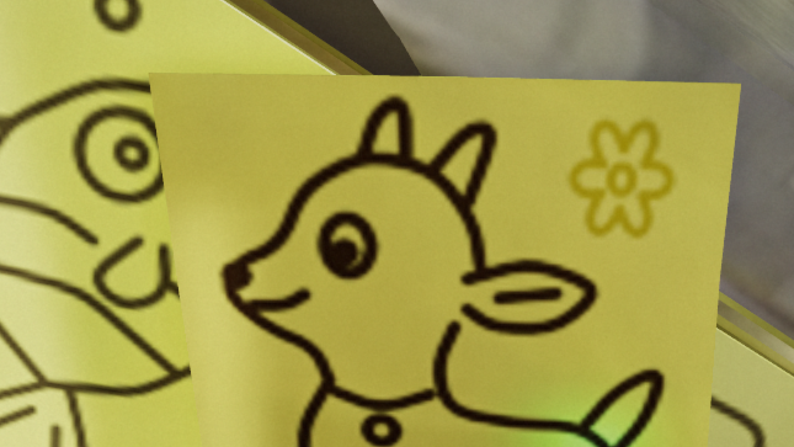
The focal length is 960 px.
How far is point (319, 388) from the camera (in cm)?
15.7
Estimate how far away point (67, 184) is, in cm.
14.8
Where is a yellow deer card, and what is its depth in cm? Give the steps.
Pixel: (454, 411)
Edges: (192, 384), (711, 396)
Apparent size = √((711 - 192)² + (396 - 384)²) = 519 px
True size ≈ 8.4 cm
Depth = focal length × true size / apparent size = 960 × 8.4 / 519 = 15.5 cm
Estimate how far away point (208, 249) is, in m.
0.15
